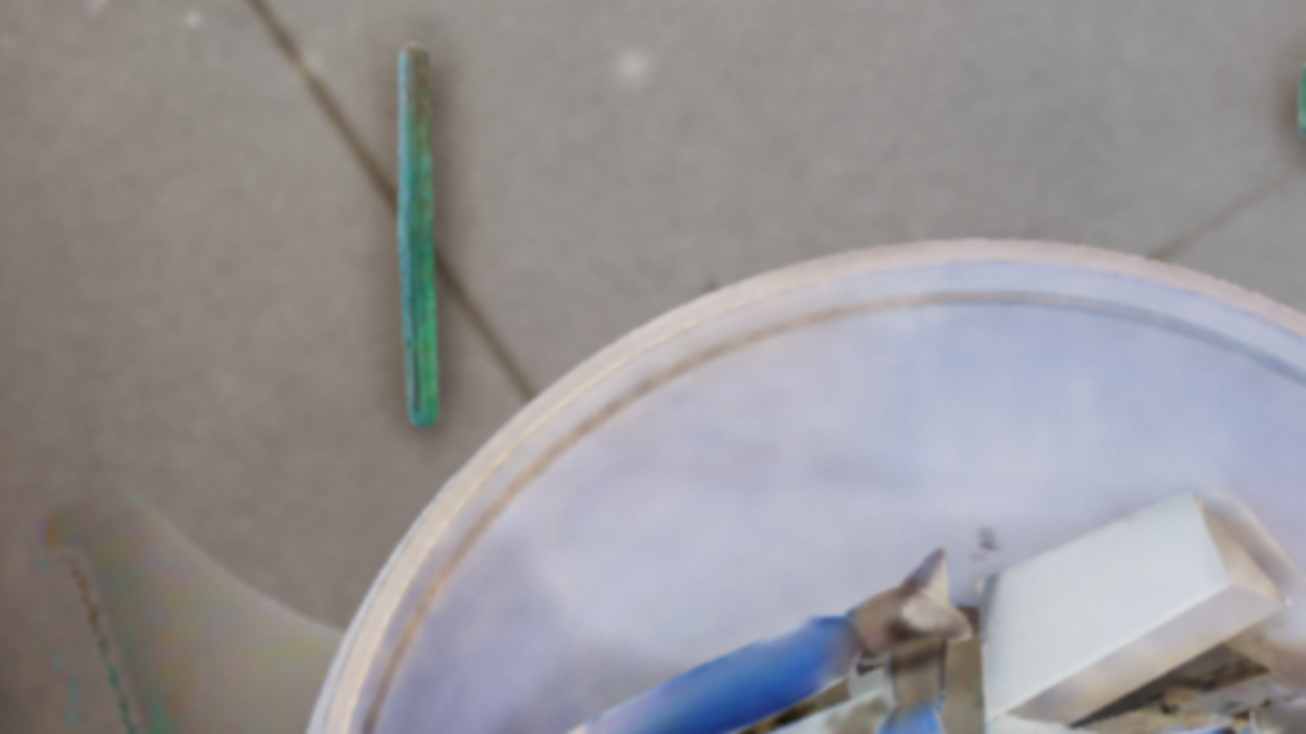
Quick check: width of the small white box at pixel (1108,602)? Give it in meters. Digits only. 0.03
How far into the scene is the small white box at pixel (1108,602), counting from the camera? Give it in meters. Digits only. 1.26
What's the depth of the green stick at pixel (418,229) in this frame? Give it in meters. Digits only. 1.40
